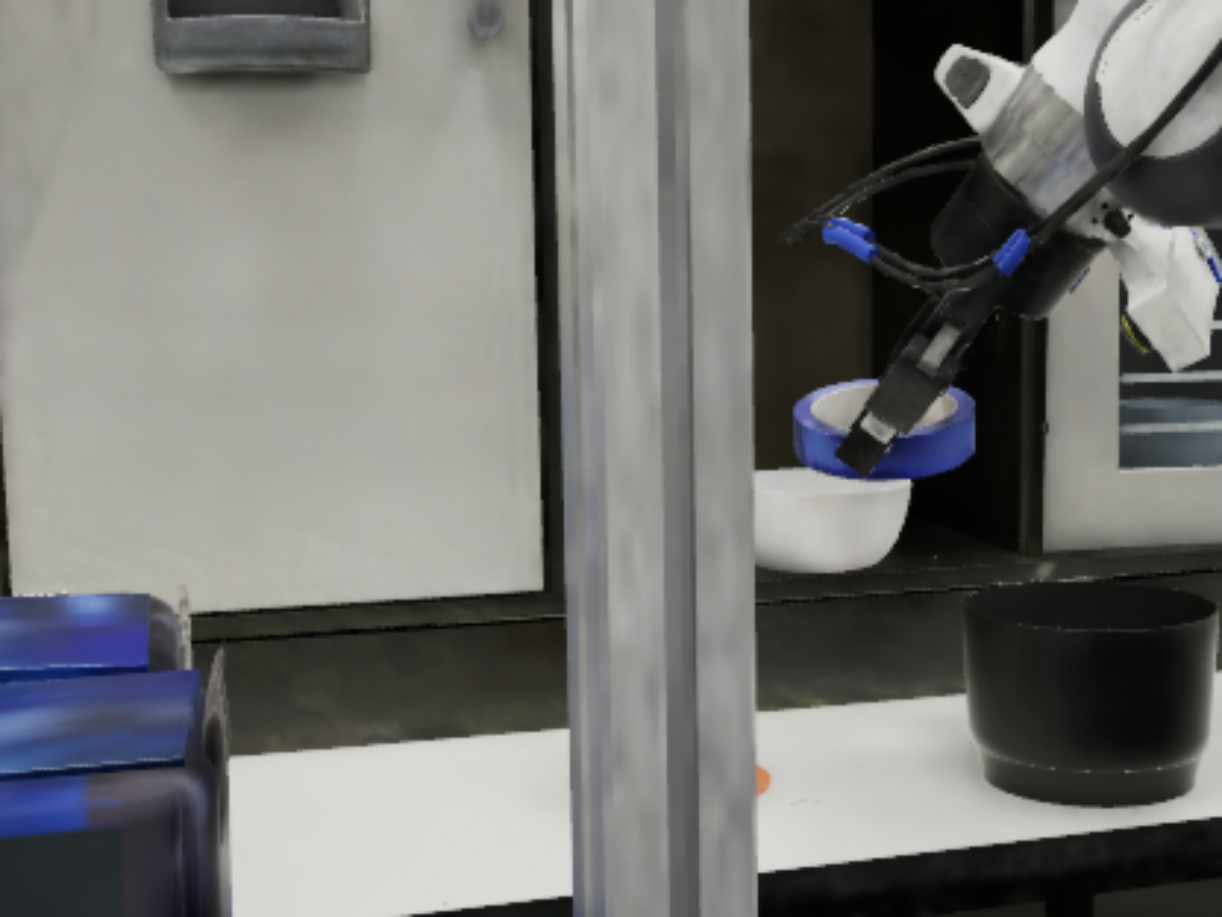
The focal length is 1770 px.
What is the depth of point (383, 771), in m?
0.930
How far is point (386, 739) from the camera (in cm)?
98.1
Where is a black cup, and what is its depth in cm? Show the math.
Position in the image: (1097, 700)
Edges: (967, 693), (1213, 693)
Apparent span = 1213 - 967 = 246 px
Actual span ~ 11.8 cm
Distance = focal length * actual span / apparent span = 1770 * 11.8 / 246 = 84.9 cm
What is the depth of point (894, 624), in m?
1.052
